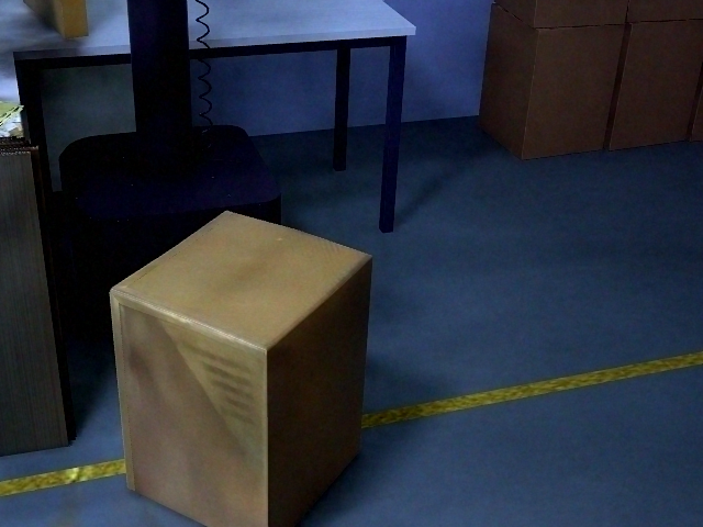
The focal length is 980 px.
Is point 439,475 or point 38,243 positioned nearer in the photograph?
point 38,243

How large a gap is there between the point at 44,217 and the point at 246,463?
71.9 centimetres

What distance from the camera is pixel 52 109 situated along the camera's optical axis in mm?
3451

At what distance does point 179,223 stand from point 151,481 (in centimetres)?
73.2

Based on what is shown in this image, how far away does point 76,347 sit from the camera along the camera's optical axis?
2776 mm

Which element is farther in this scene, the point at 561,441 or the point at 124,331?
the point at 561,441

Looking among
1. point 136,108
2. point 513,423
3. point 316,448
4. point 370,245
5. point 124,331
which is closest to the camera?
point 124,331

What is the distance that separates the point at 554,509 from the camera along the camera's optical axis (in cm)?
229.7

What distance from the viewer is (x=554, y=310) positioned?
304.9cm

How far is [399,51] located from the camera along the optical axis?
311.1 centimetres

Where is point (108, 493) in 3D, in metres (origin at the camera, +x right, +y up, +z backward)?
(-0.564, -0.534, -2.283)

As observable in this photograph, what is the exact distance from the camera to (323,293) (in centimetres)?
203.7

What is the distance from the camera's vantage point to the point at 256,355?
6.157 feet

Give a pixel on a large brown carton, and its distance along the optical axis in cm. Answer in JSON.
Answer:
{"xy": [221, 307], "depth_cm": 197.7}

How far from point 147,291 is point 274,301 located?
26.1cm

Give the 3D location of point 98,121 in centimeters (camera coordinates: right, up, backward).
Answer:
(-90.7, 50.9, -352.6)

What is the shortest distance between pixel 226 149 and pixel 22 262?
938 millimetres

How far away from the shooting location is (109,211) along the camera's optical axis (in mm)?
2623
